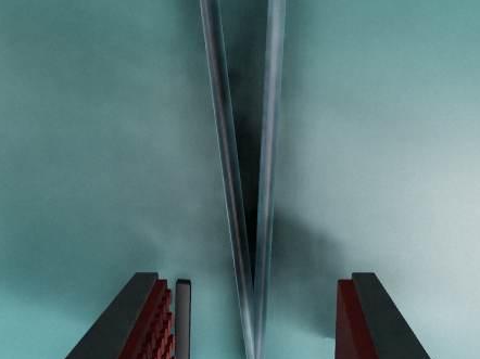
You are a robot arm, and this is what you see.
forward end effector travel left to the spot at pixel (22, 18): 0.5 inches.
lateral correction for the spot at pixel (22, 18): Left.
